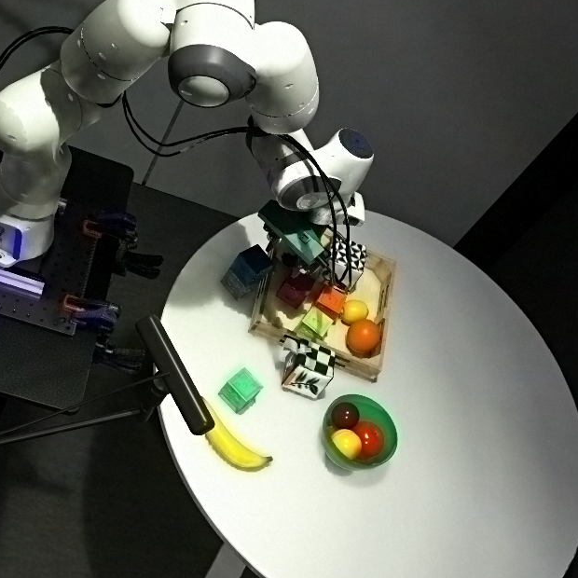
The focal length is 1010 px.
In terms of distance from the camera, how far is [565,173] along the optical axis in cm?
295.1

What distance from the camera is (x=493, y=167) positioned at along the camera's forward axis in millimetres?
2946

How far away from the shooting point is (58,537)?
7.908 feet

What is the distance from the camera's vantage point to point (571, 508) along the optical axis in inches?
84.58

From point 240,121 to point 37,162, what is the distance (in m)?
1.34

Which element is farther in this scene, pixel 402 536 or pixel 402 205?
pixel 402 205

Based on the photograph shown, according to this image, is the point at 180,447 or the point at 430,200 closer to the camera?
the point at 180,447

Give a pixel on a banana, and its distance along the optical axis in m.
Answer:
(229, 452), 1.846 m

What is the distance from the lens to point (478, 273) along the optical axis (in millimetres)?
2427

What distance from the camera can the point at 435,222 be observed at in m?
3.15

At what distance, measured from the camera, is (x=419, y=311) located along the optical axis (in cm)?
228.0

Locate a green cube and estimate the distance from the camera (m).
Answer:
(238, 395), 1.904 m

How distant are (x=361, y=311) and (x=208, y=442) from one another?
466mm

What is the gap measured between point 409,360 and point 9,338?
869 millimetres

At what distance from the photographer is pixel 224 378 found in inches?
77.33

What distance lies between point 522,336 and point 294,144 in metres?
0.93

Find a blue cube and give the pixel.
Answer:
(249, 261)

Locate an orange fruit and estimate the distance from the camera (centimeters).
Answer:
(357, 337), 208.8 centimeters

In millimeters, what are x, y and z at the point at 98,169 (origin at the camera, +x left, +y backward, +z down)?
(390, -2059, -245)

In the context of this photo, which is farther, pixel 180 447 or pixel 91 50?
pixel 180 447

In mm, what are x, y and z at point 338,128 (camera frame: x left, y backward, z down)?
(-139, -2871, -450)
